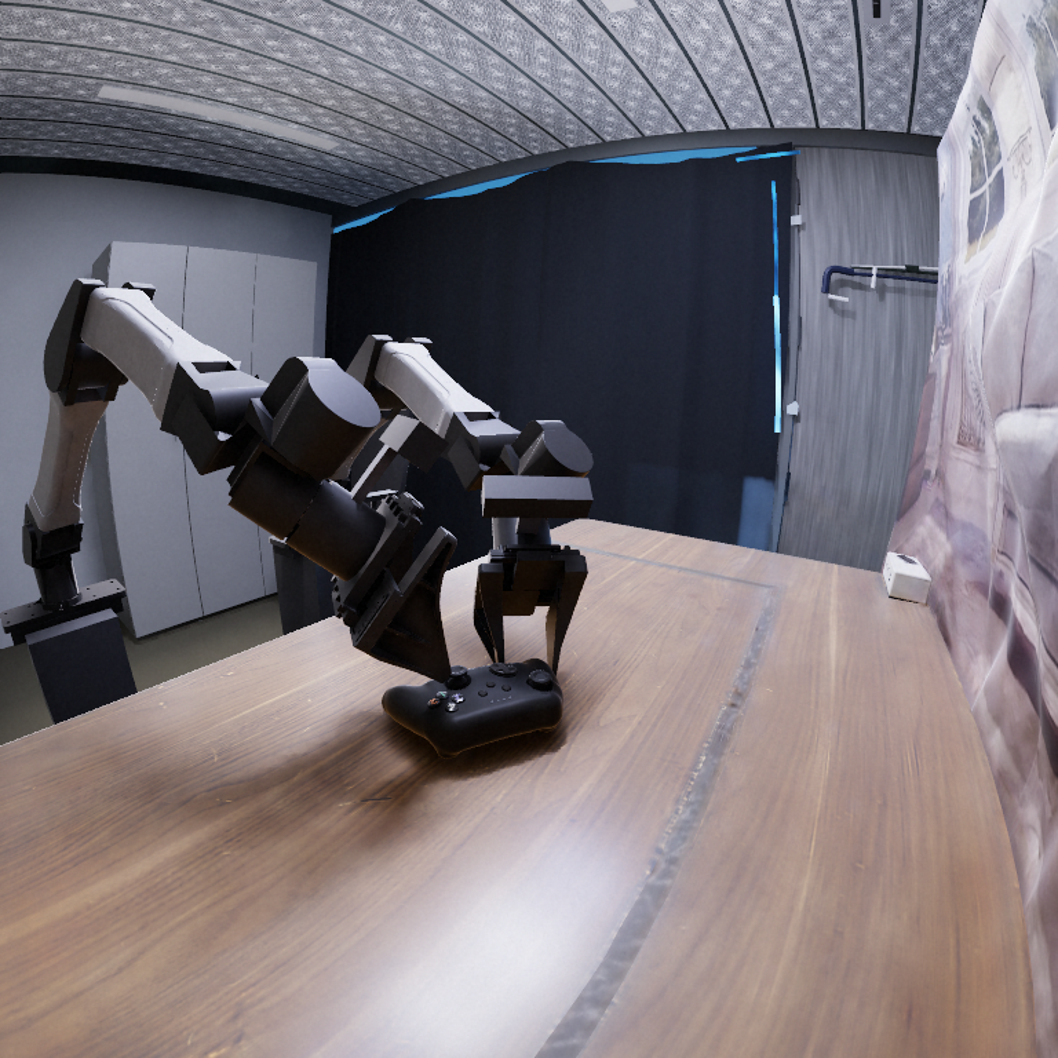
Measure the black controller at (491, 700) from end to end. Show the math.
True size ~ 13.3 cm
Edges: (402, 725), (559, 682)
Size in pixels = sqrt((559 - 402)**2 + (725 - 682)**2) = 163 px
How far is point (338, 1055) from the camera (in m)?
0.145
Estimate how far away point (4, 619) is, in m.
0.449
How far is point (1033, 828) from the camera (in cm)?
22.1
